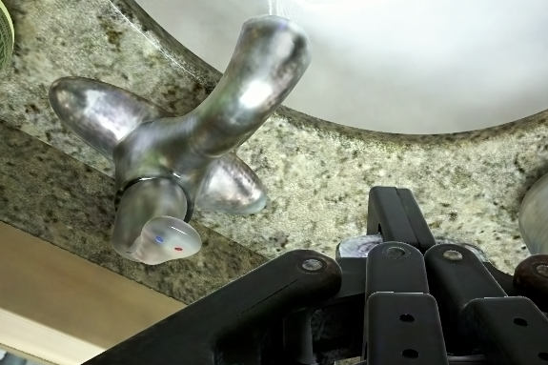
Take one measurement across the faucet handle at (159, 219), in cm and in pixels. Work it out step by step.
Real size ~ 4.6 cm
Endpoints: (111, 236), (186, 211)
Apparent size = sqrt((186 - 111)**2 + (236 - 211)**2) = 79 px
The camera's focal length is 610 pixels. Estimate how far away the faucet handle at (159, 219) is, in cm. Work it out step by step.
Depth = focal length * real size / apparent size = 610 * 4.6 / 79 = 35.5 cm
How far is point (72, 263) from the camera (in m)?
0.36
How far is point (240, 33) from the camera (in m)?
0.31
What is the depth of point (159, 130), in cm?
36.5
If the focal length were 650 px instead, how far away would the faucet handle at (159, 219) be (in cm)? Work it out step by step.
Depth = focal length * real size / apparent size = 650 * 4.6 / 79 = 37.8 cm
